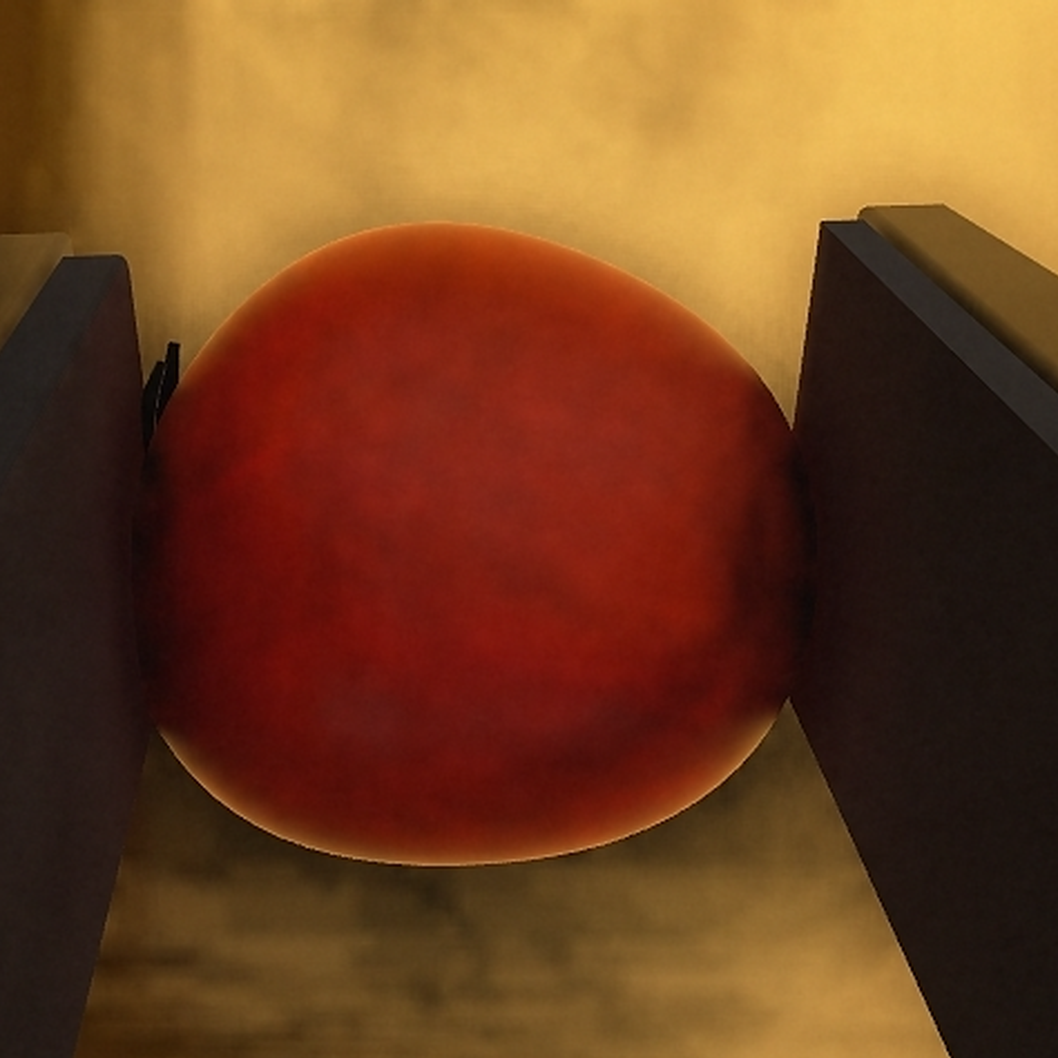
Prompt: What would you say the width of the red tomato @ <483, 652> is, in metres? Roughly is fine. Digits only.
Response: 0.03

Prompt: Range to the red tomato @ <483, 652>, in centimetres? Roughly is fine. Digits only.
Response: 6

